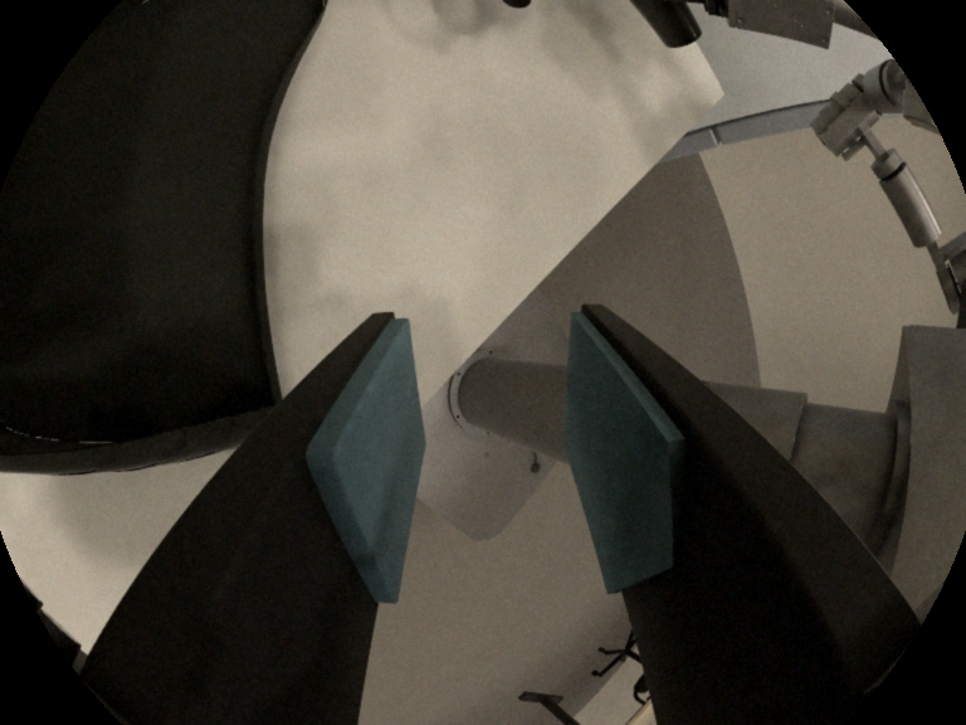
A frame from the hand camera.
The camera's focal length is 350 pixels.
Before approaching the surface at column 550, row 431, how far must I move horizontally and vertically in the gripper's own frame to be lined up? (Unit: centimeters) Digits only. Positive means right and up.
9.8, -26.2
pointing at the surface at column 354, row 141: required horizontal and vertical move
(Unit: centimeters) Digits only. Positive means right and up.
-6.2, 7.0
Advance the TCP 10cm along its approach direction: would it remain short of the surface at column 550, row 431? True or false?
true
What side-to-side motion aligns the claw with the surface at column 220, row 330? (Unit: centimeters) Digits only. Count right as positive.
-10.8
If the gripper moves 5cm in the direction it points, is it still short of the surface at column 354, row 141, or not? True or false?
true
